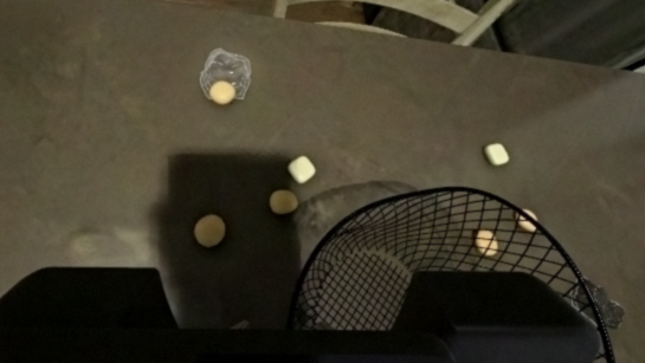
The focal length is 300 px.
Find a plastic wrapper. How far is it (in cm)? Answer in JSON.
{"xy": [227, 72], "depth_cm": 30.4}
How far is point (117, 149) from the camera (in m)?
0.259
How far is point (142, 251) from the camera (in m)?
0.235
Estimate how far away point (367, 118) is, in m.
0.335
